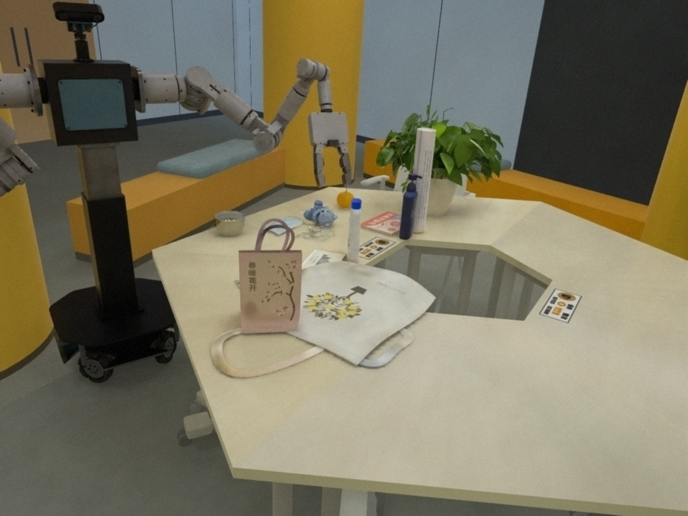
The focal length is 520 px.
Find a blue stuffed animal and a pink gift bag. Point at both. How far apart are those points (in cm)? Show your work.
Blue stuffed animal: pixel (317, 214), depth ≈ 199.7 cm
Pink gift bag: pixel (278, 293), depth ≈ 127.2 cm
Difference in the image plane ≈ 26.1 cm
Depth difference = 199.7 − 127.2 = 72.5 cm
Distance = √(difference in the image plane² + depth difference²) = √(26.1² + 72.5²) = 77.1 cm
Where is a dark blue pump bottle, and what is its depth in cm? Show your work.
Location: (408, 216)
Edge pixels: (405, 239), (410, 192)
Size in pixels = √((410 − 405)² + (239 − 192)²) = 47 px
True size ≈ 17.6 cm
Distance from the camera = focal length × true size / size in pixels = 520 × 17.6 / 47 = 194.7 cm
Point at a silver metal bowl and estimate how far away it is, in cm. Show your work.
Location: (235, 221)
Edge pixels: (213, 223), (244, 223)
Size in pixels = 244 − 213 = 31 px
True size ≈ 10.8 cm
Distance from the camera = focal length × true size / size in pixels = 520 × 10.8 / 31 = 181.2 cm
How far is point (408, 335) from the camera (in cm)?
131.3
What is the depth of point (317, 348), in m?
1.242
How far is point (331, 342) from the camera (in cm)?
125.6
